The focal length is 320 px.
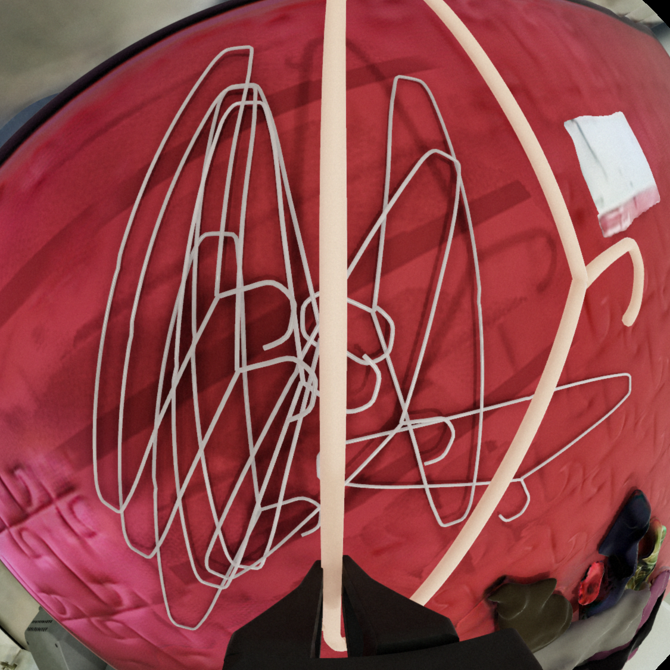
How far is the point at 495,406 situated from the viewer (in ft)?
0.779

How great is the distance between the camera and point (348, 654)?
79 mm

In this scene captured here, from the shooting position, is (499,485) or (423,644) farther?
(499,485)

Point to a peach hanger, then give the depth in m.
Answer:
(560,348), 0.126 m

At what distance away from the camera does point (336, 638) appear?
0.360 ft

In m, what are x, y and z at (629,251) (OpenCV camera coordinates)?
(0.200, -0.057, 0.150)

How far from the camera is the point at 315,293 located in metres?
0.208

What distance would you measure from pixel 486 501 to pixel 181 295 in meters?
0.203

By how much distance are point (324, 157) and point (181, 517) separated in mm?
242

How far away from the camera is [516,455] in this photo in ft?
0.405

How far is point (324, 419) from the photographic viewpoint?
0.099 metres

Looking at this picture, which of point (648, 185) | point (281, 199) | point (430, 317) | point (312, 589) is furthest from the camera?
point (648, 185)

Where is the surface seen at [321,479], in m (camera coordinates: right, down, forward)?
(-0.004, 0.049, 0.103)

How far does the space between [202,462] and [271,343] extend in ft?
0.336

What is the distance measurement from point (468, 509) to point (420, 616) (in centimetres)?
21.8

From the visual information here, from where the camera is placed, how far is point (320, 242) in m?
0.096

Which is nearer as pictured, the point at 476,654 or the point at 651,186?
the point at 476,654

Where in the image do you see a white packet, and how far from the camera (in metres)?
(609,163), 0.246 metres

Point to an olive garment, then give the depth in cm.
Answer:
[544,611], 25.9 cm

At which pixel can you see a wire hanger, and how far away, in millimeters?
[280,286], 175 millimeters

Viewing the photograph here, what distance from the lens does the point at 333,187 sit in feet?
0.303

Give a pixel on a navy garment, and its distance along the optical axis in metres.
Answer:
(638, 514), 0.266 metres
